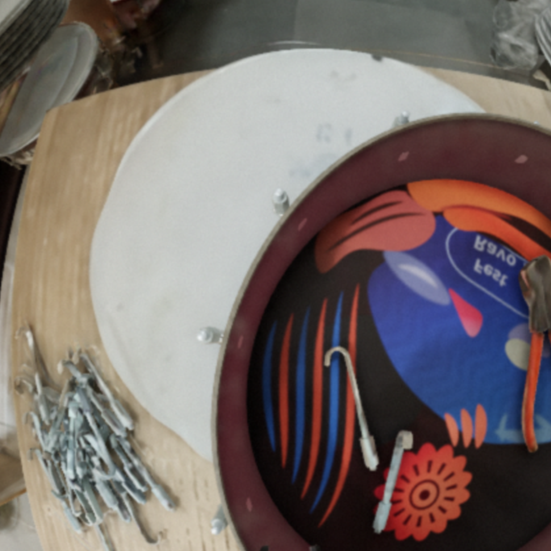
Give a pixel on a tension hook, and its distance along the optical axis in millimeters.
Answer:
(42, 400), 215 millimeters

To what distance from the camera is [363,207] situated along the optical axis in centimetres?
23.1

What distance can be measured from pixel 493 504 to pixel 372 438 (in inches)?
4.78

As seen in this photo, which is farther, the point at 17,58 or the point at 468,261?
the point at 17,58

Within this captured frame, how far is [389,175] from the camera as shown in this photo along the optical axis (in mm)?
209

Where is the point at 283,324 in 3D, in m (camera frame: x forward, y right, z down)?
(0.220, 0.005, 0.031)

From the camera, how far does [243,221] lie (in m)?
0.24

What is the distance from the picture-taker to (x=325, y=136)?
25.1 cm

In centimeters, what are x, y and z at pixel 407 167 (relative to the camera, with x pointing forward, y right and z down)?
(20.5, 8.2, -6.9)

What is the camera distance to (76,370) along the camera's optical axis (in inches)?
8.80

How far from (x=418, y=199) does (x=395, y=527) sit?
23.2cm

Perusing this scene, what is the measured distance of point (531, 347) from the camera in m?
0.20

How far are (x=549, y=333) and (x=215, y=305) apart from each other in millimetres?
241

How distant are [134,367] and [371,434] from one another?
16.6 cm

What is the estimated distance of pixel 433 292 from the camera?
0.22 meters

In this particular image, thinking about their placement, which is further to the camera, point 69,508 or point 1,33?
point 1,33

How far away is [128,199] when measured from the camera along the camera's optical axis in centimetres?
25.1

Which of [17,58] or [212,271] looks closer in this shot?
[212,271]
